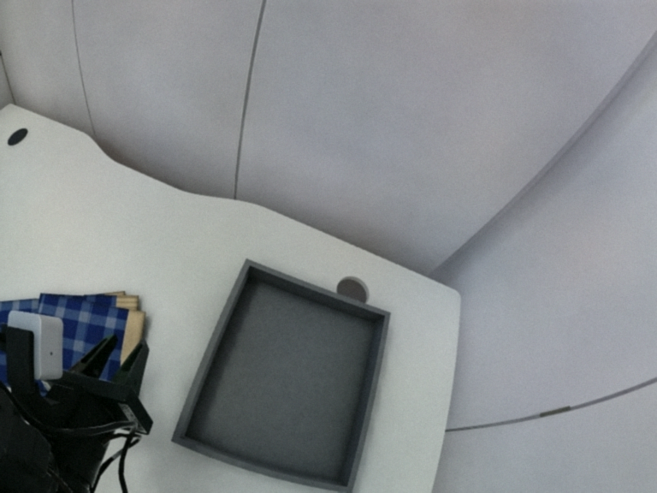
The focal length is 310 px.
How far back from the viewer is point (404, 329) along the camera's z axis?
1.471 ft

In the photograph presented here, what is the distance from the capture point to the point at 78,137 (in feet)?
1.472

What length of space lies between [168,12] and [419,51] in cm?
32.5

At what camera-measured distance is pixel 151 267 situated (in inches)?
15.03

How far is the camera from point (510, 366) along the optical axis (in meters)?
0.341

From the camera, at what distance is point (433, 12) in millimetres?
232

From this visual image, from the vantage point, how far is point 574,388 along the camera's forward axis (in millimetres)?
228

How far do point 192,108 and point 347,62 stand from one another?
25.1 cm

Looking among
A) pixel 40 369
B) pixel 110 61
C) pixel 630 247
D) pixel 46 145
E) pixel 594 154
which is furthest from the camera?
pixel 46 145

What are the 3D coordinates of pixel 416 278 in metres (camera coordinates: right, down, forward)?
(0.150, 0.055, 0.506)

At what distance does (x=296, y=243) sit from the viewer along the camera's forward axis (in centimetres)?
47.4

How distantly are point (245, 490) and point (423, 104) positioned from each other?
0.504 m

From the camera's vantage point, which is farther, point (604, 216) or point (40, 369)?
point (604, 216)

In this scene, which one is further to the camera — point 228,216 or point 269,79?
point 228,216

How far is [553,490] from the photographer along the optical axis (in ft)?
0.608

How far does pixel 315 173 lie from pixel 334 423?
0.350 m

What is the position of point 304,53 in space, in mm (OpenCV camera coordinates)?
(-27, -221, 302)
